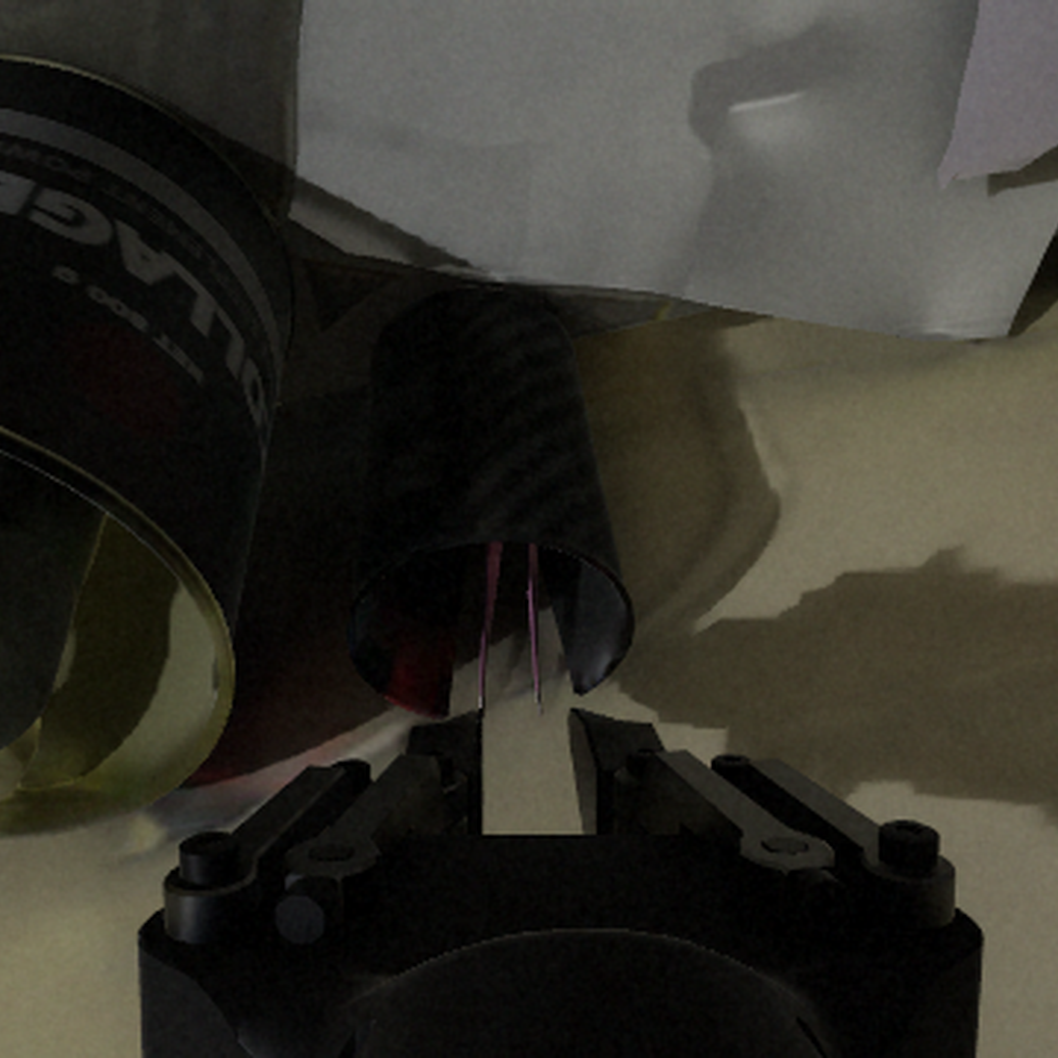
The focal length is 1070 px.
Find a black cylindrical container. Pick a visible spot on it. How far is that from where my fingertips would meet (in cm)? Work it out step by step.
Where the fingertips would meet: at (525, 721), depth: about 23.4 cm
Black cylindrical container: at (495, 386), depth: about 27.1 cm
Forward = object depth - fingertip depth = 27.1 - 23.4 = 3.7 cm
Right of the fingertips: about -0.7 cm
Down from the fingertips: about -7.9 cm
Distance = sqrt(forward^2 + right^2 + down^2) = sqrt(3.7^2 + (-0.7)^2 + (-7.9)^2) = 8.8 cm
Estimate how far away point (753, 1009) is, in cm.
8.6
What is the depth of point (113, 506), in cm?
17.9
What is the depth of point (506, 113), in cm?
27.4
